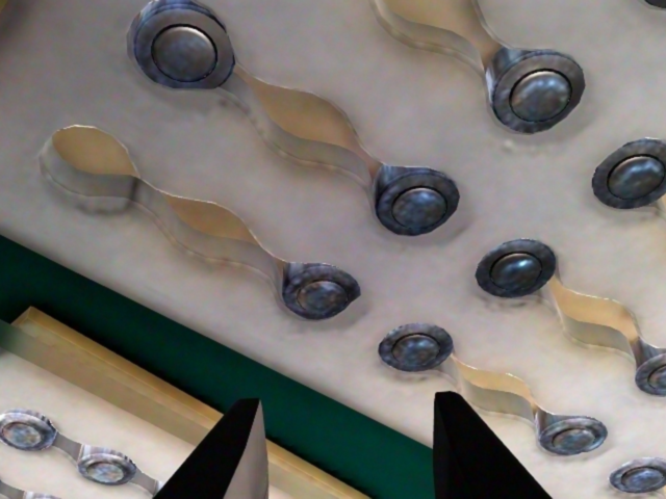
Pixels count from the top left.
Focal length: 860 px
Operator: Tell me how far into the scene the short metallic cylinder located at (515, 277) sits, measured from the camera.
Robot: Approx. 0.129 m
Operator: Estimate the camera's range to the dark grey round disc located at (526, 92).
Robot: Approx. 0.108 m
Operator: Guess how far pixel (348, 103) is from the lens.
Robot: Approx. 0.109 m
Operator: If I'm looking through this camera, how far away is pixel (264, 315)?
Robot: Approx. 0.135 m
